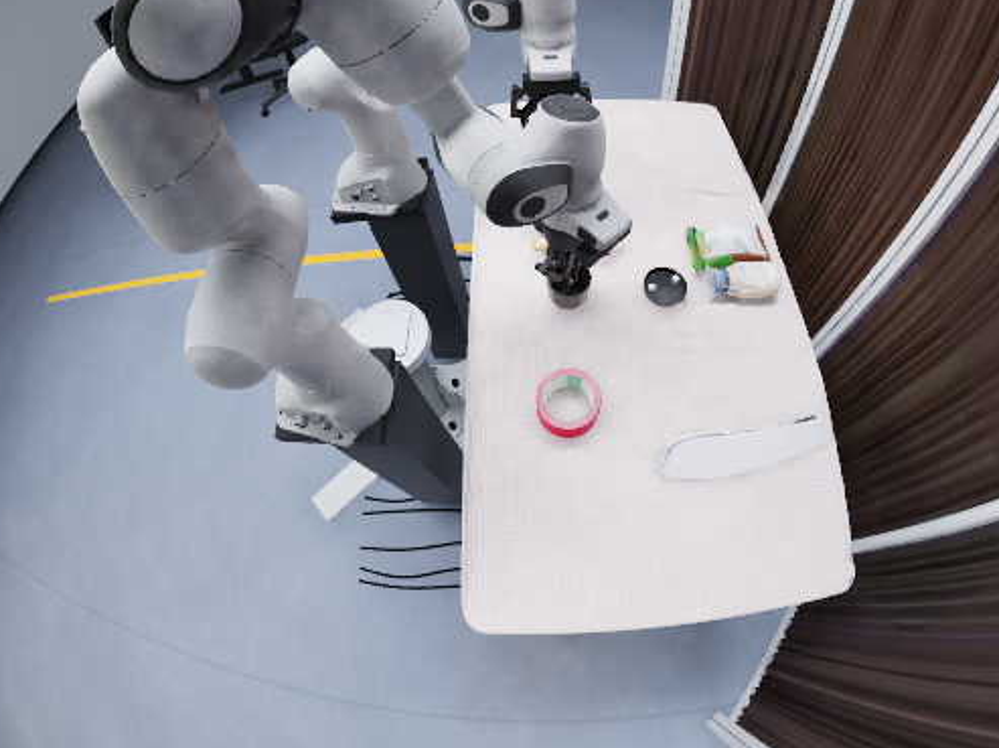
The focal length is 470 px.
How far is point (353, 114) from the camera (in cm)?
74.5
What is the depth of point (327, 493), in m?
1.394
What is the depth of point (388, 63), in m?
0.297
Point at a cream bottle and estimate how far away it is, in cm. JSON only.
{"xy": [750, 272], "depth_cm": 77.6}
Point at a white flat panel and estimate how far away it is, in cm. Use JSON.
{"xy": [746, 453], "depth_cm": 66.2}
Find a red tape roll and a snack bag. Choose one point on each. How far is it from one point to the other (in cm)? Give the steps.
Red tape roll: at (556, 378), depth ≈ 72.0 cm
Snack bag: at (718, 254), depth ≈ 80.6 cm
Offset across the image ≈ 38.0 cm
Depth offset = 80.6 - 72.0 = 8.6 cm
Total distance = sqrt(offset across the image^2 + depth offset^2) = sqrt(38.0^2 + 8.6^2) = 39.0 cm
